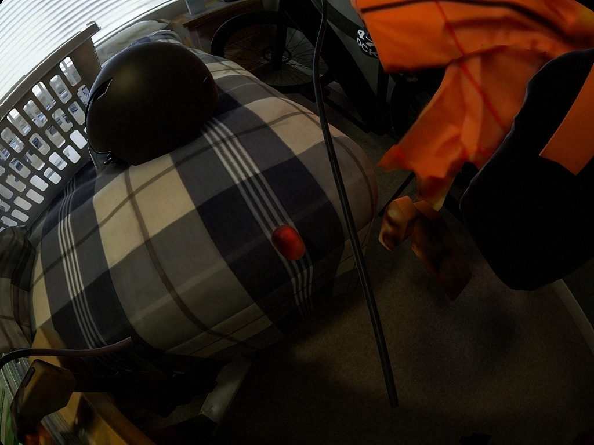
(1) Find the depth of the black helmet at (141, 105). (in inches)
Solution: 10.7
(2) Quick check: how far is the black helmet at (141, 105) from the white laundry basket at (40, 177), in inches?
Solution: 13.1
(3) Would you say the point at (177, 253) sits under 25 in away from the camera?
Solution: yep
